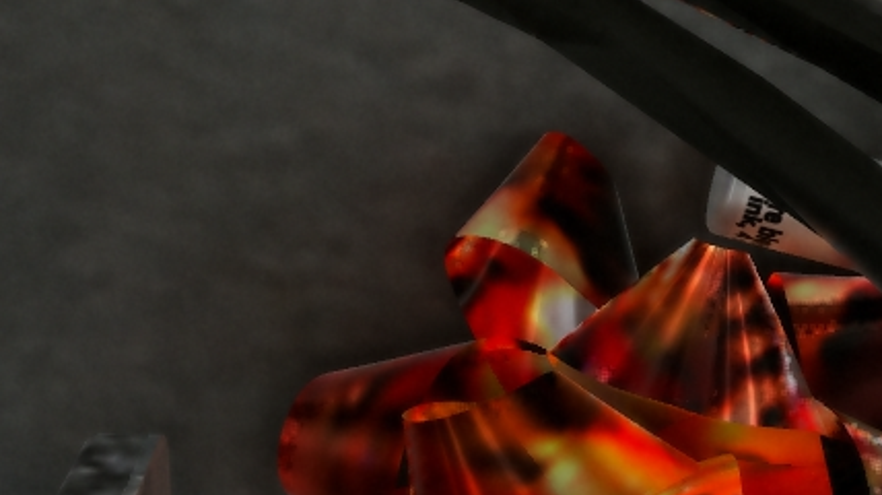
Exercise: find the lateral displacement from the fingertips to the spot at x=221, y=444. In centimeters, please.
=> It's 4.2 cm to the left.
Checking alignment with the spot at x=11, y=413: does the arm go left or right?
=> I'm going with left.
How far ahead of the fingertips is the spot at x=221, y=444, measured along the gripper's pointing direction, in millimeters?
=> 9 mm or so.
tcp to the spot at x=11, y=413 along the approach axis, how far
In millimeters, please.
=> Looks like 8 mm.
